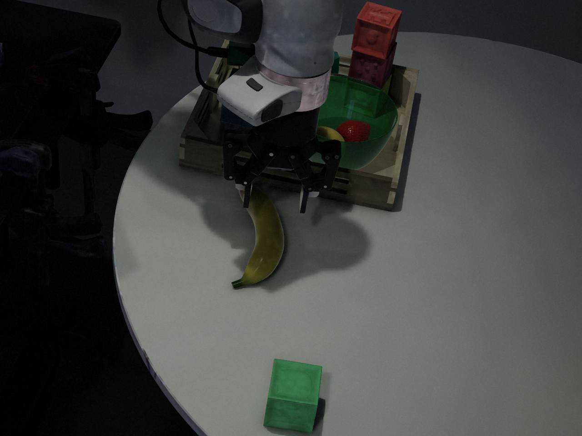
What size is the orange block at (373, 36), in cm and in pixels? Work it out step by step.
Actual size ≈ 7.4 cm
Endpoints: (368, 55), (382, 6)
Size in the image = sqrt((382 - 368)^2 + (55 - 6)^2) = 51 px
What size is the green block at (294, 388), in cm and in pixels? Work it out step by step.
Actual size ≈ 7.4 cm
Endpoints: (288, 429), (299, 362)
Size in the image = sqrt((299 - 288)^2 + (429 - 362)^2) = 68 px
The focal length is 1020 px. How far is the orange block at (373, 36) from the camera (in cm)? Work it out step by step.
Depth = focal length * actual size / size in the image = 1020 * 7.4 / 51 = 148.0 cm
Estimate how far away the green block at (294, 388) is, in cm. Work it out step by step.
Depth = focal length * actual size / size in the image = 1020 * 7.4 / 68 = 111.0 cm
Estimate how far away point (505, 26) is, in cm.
224.5
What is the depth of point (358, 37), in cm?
146.9
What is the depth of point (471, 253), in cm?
135.4
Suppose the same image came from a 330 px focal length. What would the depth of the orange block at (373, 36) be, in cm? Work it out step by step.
Depth = focal length * actual size / size in the image = 330 * 7.4 / 51 = 47.9 cm
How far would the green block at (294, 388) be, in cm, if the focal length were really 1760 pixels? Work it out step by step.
Depth = focal length * actual size / size in the image = 1760 * 7.4 / 68 = 191.5 cm
